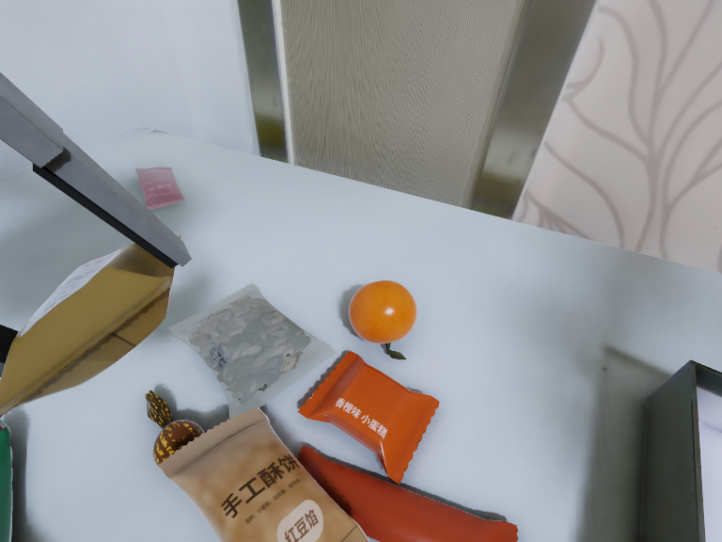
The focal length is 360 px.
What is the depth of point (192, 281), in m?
0.29
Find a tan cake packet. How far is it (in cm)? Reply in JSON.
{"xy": [233, 464], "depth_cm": 14.9}
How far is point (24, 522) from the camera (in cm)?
16.9
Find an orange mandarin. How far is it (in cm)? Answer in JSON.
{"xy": [375, 309], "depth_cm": 22.4}
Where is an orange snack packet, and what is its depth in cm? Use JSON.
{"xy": [347, 394], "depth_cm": 20.2}
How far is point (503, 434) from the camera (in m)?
0.21
